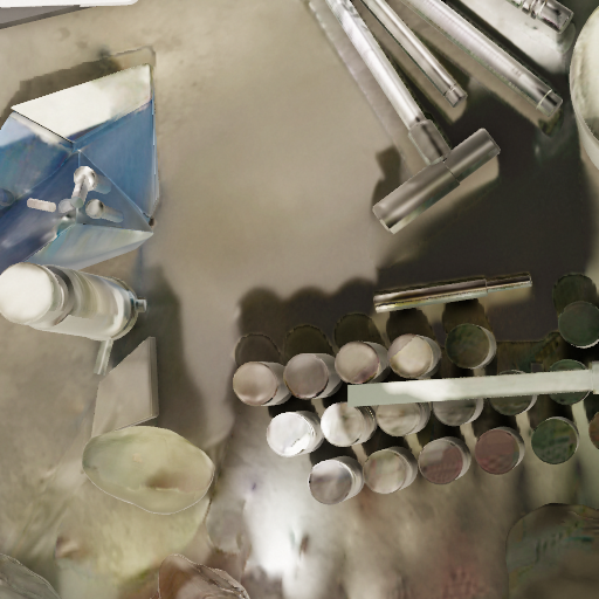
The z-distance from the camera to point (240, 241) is 168 centimeters.
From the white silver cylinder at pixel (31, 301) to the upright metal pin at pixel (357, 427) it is 32 centimeters.
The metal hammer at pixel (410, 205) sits 161 centimeters from the camera.
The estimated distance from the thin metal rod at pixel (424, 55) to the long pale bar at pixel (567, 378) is 35 centimeters.
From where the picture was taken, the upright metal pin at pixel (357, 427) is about 156 centimeters away.
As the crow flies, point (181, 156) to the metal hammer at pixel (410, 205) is 24 centimeters.
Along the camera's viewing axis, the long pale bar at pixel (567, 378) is 152 centimeters out.
